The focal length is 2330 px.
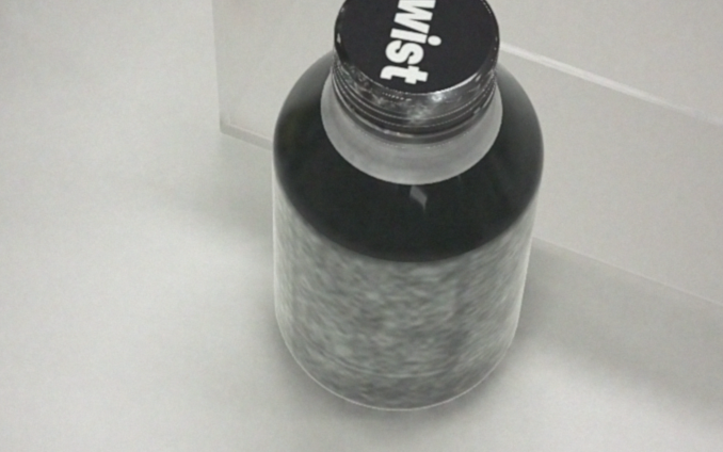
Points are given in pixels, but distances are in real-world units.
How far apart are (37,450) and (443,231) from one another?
0.14 metres

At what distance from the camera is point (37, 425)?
611 millimetres

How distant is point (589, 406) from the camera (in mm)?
617

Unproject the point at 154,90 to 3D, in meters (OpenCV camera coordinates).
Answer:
(-0.059, -0.039, 0.665)

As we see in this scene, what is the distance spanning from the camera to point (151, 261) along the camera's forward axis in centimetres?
63.7

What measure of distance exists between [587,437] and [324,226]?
11.3 cm

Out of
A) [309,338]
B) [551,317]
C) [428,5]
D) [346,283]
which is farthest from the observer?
[551,317]

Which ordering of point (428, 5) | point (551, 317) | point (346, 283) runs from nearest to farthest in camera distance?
point (428, 5) → point (346, 283) → point (551, 317)

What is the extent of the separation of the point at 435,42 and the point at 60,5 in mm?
197

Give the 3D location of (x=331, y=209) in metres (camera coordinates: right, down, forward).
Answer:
(-0.007, -0.004, 0.538)

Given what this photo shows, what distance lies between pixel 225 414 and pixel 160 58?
4.55 inches

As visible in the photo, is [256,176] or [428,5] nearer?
[428,5]

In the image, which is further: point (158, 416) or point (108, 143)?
point (108, 143)

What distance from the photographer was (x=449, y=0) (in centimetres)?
52.0

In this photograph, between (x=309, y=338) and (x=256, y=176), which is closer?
(x=309, y=338)

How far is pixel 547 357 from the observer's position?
24.58 inches

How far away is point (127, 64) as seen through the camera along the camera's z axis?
670mm

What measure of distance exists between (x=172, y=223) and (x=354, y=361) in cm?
8.3

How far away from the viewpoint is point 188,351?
0.62m

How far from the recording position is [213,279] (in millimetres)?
634

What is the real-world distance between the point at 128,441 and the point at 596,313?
13.1 cm

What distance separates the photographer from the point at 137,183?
2.130ft

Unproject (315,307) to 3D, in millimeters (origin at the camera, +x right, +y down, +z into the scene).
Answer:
(-11, 20, 575)
